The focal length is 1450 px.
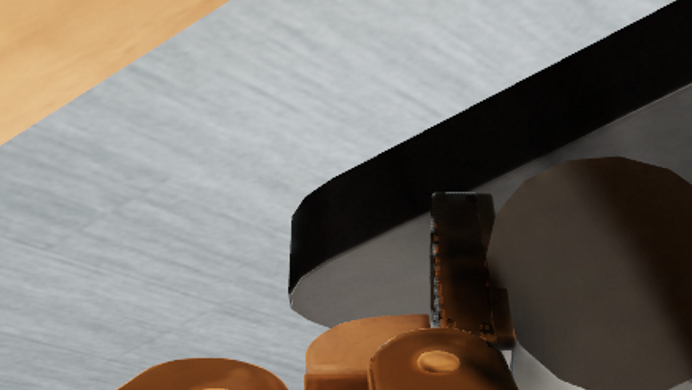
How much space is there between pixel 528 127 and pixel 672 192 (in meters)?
0.154

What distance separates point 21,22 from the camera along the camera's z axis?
0.191 meters

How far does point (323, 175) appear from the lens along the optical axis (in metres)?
2.075

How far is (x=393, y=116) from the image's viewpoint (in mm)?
1965

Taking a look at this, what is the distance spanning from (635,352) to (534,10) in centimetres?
168.8

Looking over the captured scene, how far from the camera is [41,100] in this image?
20.7 centimetres

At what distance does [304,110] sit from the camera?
6.256 ft

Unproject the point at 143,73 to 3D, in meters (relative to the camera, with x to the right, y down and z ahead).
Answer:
(-0.245, -0.147, 1.762)

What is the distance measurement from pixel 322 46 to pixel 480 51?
0.217m

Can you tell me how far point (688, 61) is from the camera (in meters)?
0.273

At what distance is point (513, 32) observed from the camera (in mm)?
1833

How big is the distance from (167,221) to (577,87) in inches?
72.80

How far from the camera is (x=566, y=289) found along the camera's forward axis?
0.456 feet

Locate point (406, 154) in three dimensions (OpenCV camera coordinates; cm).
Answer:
(1.3, -0.9, 30.7)

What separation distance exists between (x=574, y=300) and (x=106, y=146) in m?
1.789

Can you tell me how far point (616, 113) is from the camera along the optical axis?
27.9 cm

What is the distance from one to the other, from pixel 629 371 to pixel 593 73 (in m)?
0.153

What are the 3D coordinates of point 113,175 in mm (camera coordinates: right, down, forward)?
(-313, -27, 1963)
